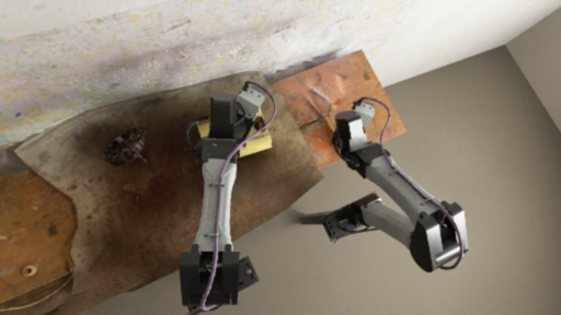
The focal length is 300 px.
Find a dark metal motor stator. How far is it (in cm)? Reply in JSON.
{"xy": [118, 152], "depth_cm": 81.1}
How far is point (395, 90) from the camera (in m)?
1.96
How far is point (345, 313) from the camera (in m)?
1.61
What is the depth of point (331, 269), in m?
1.66
